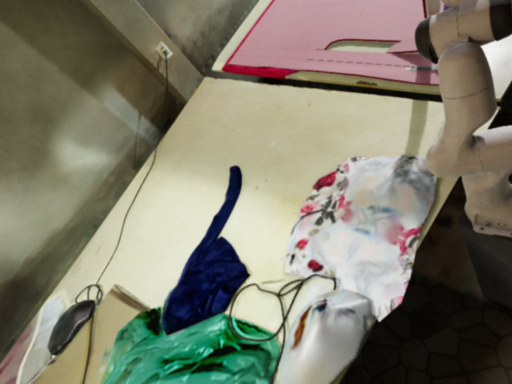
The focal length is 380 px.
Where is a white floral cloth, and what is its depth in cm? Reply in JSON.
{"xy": [356, 229], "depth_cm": 147.1}
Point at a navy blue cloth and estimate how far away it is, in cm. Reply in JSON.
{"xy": [209, 298], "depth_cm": 172.3}
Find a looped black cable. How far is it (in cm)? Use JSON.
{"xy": [271, 381], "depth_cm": 137.9}
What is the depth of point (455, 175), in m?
1.038
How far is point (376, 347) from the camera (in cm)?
206.7
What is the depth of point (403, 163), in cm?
143.7
